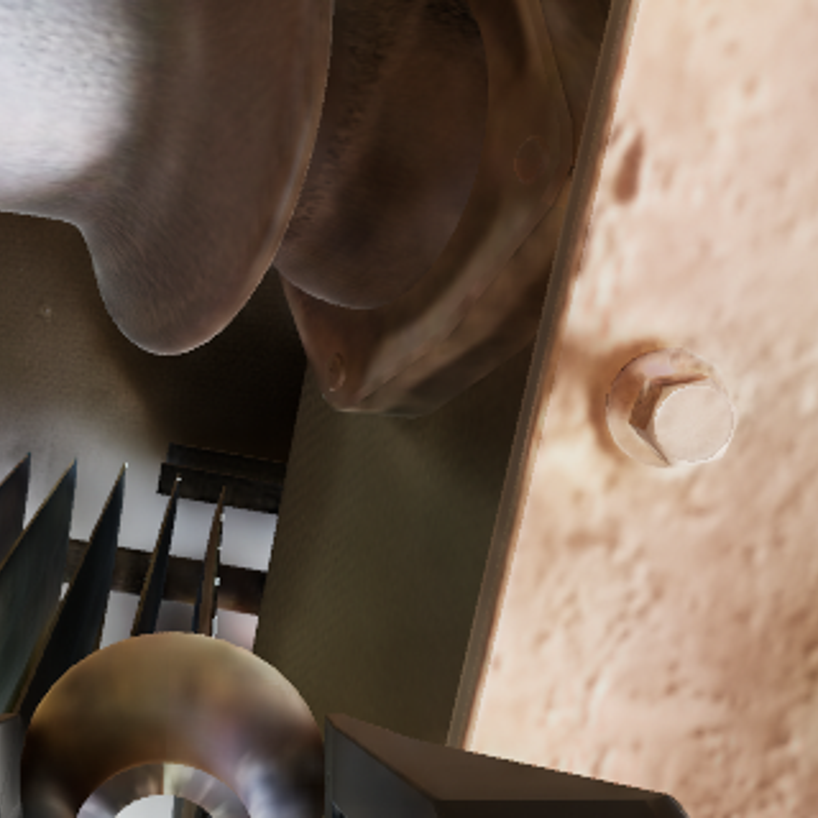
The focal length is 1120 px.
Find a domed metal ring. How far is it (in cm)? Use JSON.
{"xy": [185, 688], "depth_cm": 14.5}
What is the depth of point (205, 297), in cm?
26.7
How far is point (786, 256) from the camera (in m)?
0.211
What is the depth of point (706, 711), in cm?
22.7
